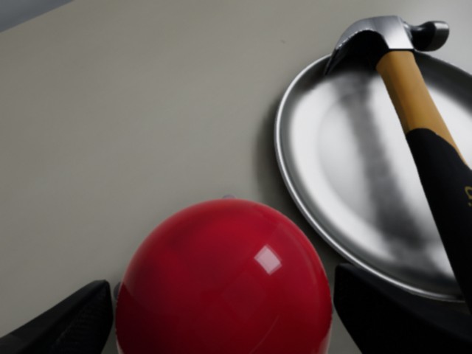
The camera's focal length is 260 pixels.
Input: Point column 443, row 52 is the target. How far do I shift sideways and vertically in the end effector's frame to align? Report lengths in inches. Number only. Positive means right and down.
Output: [8.6, -5.6]
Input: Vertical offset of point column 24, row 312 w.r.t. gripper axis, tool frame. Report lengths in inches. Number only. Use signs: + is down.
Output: 1.1
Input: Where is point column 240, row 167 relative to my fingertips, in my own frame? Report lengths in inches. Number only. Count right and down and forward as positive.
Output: [0.5, -1.7, 3.1]
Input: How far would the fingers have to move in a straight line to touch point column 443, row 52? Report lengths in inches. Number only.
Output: 11.8
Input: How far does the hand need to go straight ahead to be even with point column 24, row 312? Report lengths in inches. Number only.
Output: 1.2
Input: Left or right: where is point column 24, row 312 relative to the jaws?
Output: left
